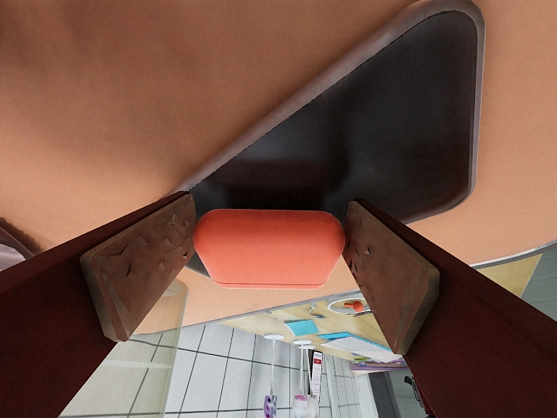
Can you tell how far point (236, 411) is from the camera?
Along the camera's viewing axis, point (236, 411) is 0.464 m out.
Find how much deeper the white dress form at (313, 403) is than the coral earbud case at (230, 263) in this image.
The additional distance from the camera to the white dress form at (313, 403), beyond the coral earbud case at (230, 263), is 0.506 m.
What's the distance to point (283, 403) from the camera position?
In this image, the depth of point (283, 403) is roughly 0.582 m.
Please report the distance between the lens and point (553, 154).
Point (553, 154) has a depth from the camera of 0.073 m.
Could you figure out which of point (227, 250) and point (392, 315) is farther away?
Between point (227, 250) and point (392, 315), the object deeper in the scene is point (227, 250).
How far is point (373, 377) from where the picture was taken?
The estimated depth of point (373, 377) from the camera is 1.009 m.
